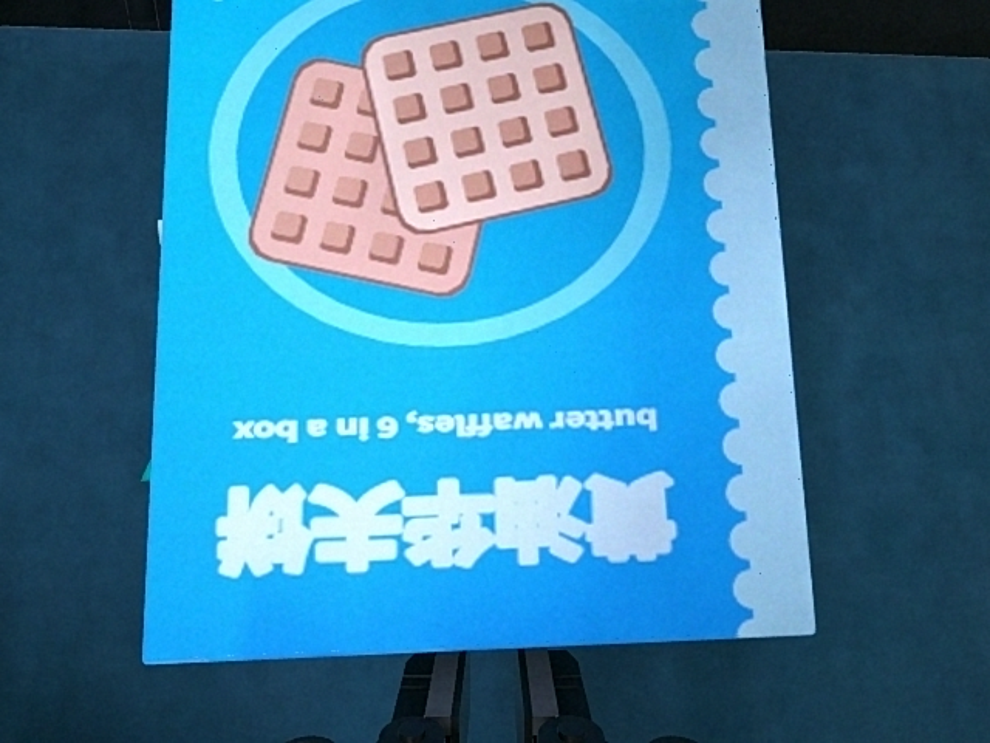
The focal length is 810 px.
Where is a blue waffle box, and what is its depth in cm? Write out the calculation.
Pixel: (522, 369)
Endpoints: (157, 332), (788, 332)
Size in the image = 788 - 157 = 631 px
Real size: about 13.6 cm
Distance = focal length * real size / size in the image = 810 * 13.6 / 631 = 17.5 cm
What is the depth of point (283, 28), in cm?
18.9
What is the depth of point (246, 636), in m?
0.163
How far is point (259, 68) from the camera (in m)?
0.187
